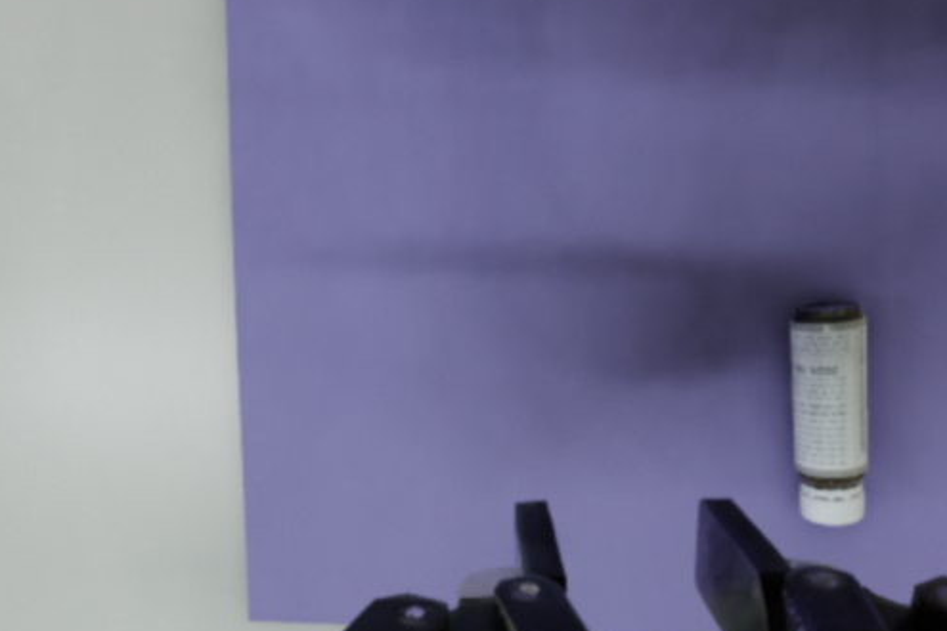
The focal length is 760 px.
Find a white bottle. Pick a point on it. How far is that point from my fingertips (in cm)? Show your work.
Where the fingertips would meet: pixel (619, 538), depth ~ 17.1 cm
White bottle: pixel (836, 366), depth ~ 25.8 cm
Ahead = object depth - fingertip depth = 25.8 - 17.1 = 8.7 cm
Right of the fingertips ~ 8.8 cm
Down from the fingertips ~ -4.2 cm
Distance = sqrt(ahead**2 + right**2 + down**2) = sqrt(8.7**2 + 8.8**2 + (-4.2)**2) = 13.1 cm
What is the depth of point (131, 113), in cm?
25.6
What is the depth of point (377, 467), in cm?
28.4
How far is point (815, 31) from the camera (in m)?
0.255
